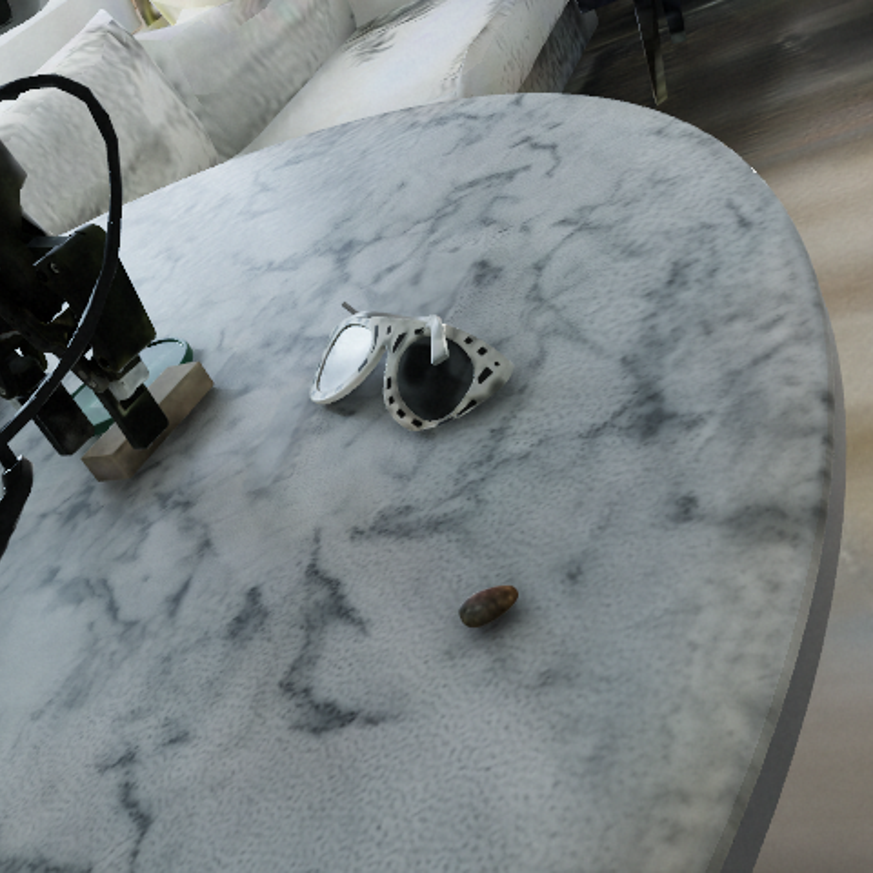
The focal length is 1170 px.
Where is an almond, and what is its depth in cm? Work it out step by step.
Location: (479, 613)
Edges: (460, 619), (517, 591)
Size in pixels = √((517 − 460)² + (619 − 591)²) = 64 px
Real size ≈ 1.9 cm
Depth = focal length × real size / size in pixels = 1170 × 1.9 / 64 = 34.7 cm
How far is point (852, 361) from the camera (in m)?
1.660
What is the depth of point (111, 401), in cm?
52.6
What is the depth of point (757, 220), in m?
0.488
